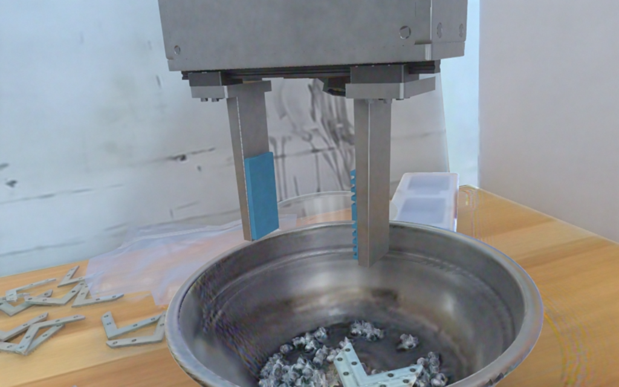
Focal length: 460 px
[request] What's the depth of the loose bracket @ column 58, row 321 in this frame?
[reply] 37.7 cm.
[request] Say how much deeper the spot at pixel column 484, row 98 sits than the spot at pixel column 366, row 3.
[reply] 40.4 cm.
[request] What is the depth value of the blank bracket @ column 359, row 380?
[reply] 27.0 cm.
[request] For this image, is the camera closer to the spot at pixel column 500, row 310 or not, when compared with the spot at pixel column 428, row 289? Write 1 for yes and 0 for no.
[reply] 1
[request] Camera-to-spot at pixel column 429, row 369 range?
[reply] 28.2 cm.
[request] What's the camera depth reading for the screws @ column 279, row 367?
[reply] 29.5 cm.
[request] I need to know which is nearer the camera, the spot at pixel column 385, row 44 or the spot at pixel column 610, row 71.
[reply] The spot at pixel column 385, row 44.
